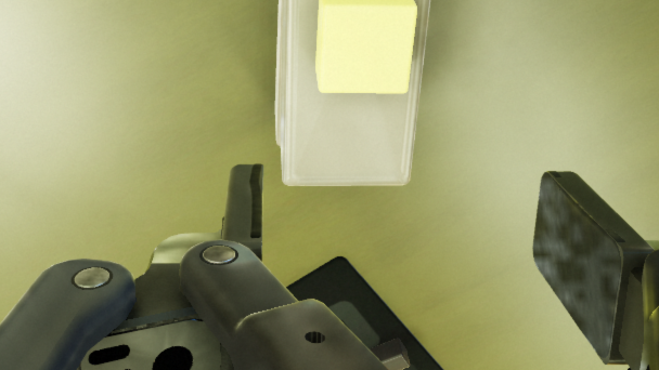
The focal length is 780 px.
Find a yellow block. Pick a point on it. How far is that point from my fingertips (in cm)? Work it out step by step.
Where the fingertips would meet: at (396, 202), depth ~ 17.1 cm
Yellow block: at (354, 38), depth ~ 23.5 cm
Forward = object depth - fingertip depth = 23.5 - 17.1 = 6.4 cm
Right of the fingertips ~ -0.3 cm
Down from the fingertips ~ -4.0 cm
Distance = sqrt(forward**2 + right**2 + down**2) = sqrt(6.4**2 + (-0.3)**2 + (-4.0)**2) = 7.6 cm
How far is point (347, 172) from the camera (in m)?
0.28
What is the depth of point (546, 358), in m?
0.41
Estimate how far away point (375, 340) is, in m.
0.39
